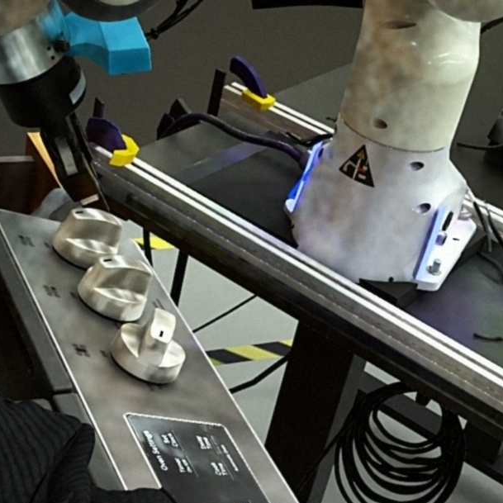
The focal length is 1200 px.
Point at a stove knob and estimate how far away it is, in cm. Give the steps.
Location: (156, 345)
Endpoints: (134, 378), (167, 312)
Apparent size = √((167 − 134)² + (378 − 312)²) = 74 px
Physical size ≈ 5.3 cm
Distance = focal length × physical size ÷ apparent size = 1200 × 5.3 ÷ 74 = 85.9 cm
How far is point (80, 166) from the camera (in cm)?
103.1
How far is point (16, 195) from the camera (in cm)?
133.0
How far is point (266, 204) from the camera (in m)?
1.254
